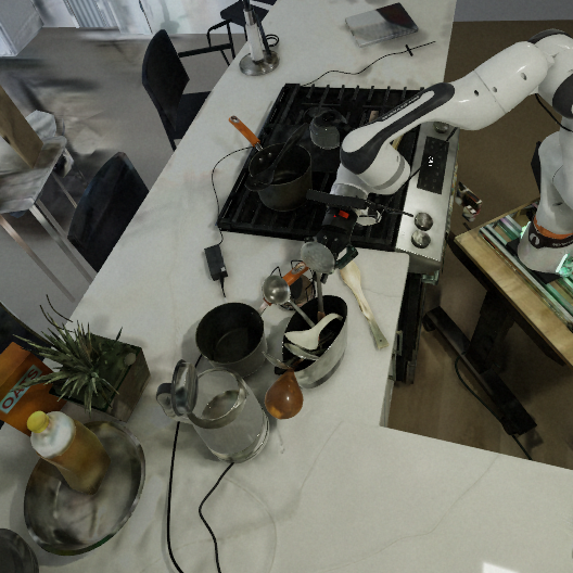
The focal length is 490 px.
Determine whether the small pot at (226, 333) is positioned farther from the camera than the potted plant at (119, 373).
A. Yes B. No
A
Determine whether the grey bowl at (63, 522) is positioned farther from the camera than the surface at (66, 404).
A. No B. Yes
A
Determine whether the oil bottle at (54, 446) is positioned farther from the camera than the white spoon at (303, 341).
A. Yes B. No
B
Determine whether the surface at (327, 0) is positioned farther from the camera than the steel skimmer at (318, 257).
A. No B. Yes
B
